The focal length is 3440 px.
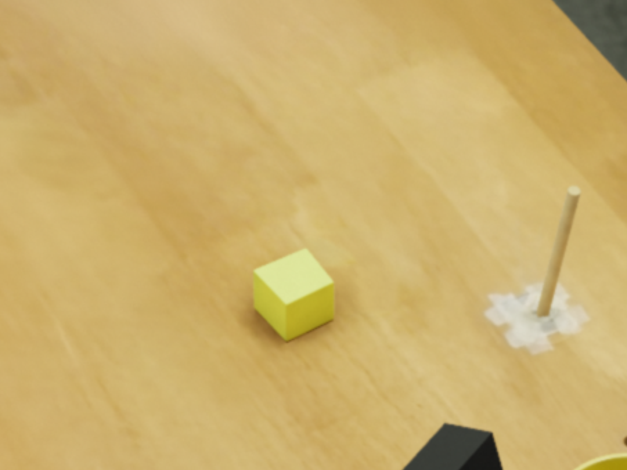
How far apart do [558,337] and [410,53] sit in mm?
241

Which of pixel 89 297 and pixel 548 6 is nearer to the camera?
pixel 89 297

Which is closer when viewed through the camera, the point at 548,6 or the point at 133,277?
the point at 133,277

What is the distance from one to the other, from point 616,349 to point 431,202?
14.5cm

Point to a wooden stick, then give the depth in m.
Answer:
[532,321], 1.812 m

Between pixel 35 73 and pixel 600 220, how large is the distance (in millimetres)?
332

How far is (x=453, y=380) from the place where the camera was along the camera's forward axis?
178.3cm

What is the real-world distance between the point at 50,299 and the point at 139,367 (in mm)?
69

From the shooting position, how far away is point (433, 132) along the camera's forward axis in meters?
1.93

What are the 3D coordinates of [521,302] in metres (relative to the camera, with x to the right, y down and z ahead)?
(0.110, 0.036, 1.826)

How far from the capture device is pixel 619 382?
178.7cm

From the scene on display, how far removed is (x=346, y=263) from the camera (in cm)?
184.4

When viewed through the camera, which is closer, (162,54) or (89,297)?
(89,297)

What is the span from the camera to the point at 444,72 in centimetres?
196.3

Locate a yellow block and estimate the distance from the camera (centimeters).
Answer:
(283, 285), 179.1 centimeters

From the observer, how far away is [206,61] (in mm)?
1961

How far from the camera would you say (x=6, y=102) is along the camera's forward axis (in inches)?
75.92

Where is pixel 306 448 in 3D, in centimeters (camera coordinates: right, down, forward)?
(-0.4, 10.8, 174.4)

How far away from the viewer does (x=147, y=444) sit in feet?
5.71
